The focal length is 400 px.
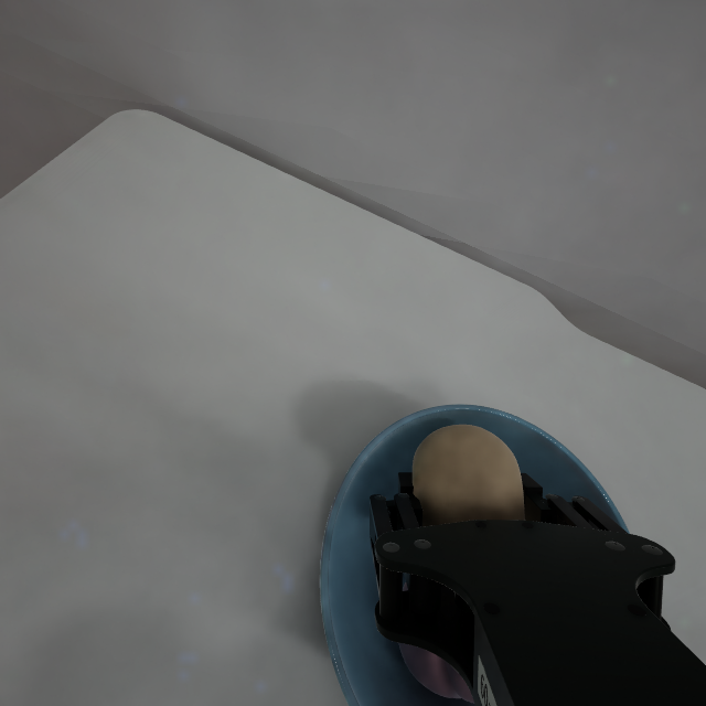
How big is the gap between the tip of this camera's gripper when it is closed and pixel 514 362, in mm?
159

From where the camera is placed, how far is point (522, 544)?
5.00 inches

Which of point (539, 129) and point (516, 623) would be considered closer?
point (516, 623)

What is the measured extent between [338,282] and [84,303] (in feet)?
0.564

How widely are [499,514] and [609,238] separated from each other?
0.247 metres

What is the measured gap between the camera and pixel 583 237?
0.309m

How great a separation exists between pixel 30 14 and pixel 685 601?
642 mm

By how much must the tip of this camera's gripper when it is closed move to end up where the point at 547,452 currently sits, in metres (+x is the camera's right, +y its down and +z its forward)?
(0.049, -0.016, 0.017)

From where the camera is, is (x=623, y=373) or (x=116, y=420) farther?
(x=623, y=373)

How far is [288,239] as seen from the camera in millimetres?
322

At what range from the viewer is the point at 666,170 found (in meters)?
0.254

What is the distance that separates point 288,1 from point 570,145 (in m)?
0.201

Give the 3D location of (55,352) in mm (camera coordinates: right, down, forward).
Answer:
(-178, 0, 240)

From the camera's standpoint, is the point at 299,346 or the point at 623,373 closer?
the point at 299,346

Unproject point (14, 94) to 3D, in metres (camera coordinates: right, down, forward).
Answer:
(-0.331, -0.253, 0.393)

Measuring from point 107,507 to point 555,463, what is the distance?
0.775 ft

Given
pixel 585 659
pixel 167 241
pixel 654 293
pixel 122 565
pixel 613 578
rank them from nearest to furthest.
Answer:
pixel 585 659 → pixel 613 578 → pixel 122 565 → pixel 167 241 → pixel 654 293

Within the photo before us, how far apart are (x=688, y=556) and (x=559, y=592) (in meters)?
0.260

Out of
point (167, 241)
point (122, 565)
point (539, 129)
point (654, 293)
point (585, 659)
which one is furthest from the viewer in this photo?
point (654, 293)

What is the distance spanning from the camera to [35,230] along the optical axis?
274 mm

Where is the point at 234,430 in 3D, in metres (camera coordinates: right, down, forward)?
(-0.072, 0.047, 0.244)

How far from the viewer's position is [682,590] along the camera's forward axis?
0.868 feet

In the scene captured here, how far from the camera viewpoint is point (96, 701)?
0.177m

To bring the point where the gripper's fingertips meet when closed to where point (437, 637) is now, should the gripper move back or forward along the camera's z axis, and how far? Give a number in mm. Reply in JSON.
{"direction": "back", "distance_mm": 76}

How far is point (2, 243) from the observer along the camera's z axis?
0.866 feet

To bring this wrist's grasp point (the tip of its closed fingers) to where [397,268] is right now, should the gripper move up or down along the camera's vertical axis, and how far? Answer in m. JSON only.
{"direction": "up", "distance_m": 0.138}

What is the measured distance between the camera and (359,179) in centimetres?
33.6
